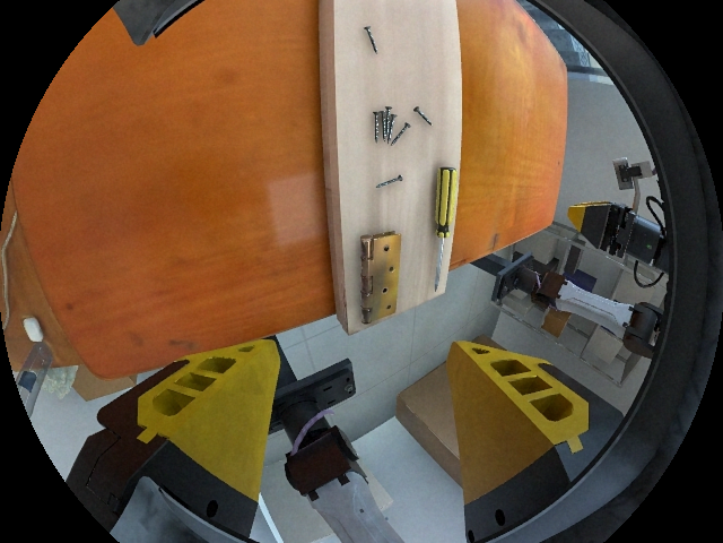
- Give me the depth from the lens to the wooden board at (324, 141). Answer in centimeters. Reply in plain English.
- The distance between the lens and the wooden board at (324, 141) is 21.4 cm.
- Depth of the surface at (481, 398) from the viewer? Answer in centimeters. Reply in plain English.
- The depth at the surface at (481, 398) is 6.3 cm.
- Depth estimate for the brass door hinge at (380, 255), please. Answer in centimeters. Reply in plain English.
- The estimated depth of the brass door hinge at (380, 255) from the camera is 25.2 cm.
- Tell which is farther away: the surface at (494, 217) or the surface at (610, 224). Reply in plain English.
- Comparing the surface at (494, 217) with the surface at (610, 224), the object at greater depth is the surface at (494, 217).
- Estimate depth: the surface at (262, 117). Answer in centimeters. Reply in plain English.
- Along the camera's viewing axis, the surface at (262, 117) is 17.9 cm out.
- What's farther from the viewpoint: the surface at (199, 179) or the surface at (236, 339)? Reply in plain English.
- In this photo, of the surface at (199, 179) and the surface at (236, 339), the more distant one is the surface at (236, 339).
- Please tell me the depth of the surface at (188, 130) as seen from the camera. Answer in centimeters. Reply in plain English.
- The surface at (188, 130) sits 15.0 cm from the camera.
